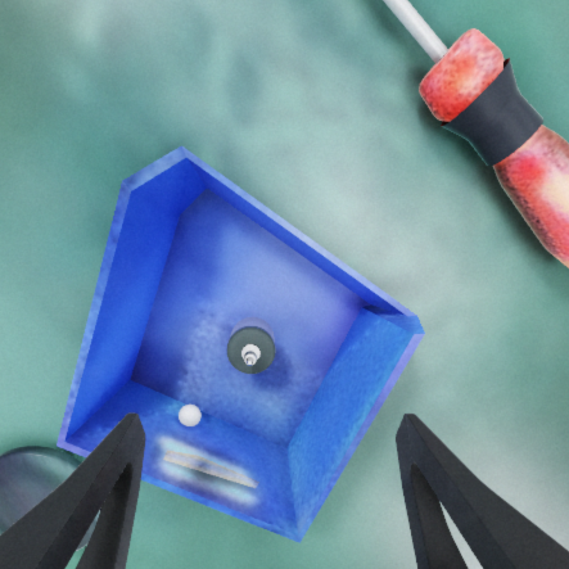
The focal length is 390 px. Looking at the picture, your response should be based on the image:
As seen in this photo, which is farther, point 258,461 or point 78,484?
point 258,461

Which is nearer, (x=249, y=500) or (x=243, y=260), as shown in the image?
(x=249, y=500)

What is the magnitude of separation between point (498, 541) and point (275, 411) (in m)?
0.133

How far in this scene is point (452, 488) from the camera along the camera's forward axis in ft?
0.294

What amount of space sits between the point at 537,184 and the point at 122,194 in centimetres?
15.4

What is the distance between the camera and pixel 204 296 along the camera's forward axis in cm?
18.5

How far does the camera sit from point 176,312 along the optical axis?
18.5 centimetres

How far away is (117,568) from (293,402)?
4.46 inches

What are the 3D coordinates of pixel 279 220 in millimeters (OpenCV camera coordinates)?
(-3, -22, 155)

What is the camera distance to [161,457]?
15.3 centimetres

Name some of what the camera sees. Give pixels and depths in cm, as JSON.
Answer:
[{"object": "red screwdriver", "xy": [515, 131], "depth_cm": 16.3}, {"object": "small grey motor", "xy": [258, 339], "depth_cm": 16.5}, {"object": "blue parts bin", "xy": [150, 324], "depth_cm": 18.5}]

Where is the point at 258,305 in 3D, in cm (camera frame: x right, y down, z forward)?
(-1.3, 1.2, 18.7)

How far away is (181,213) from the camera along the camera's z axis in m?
0.179

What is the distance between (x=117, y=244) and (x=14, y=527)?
0.287 ft

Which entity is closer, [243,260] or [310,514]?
[310,514]

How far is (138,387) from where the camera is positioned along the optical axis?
186 millimetres

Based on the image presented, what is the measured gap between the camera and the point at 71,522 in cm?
7.4

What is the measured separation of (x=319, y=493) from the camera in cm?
15.0
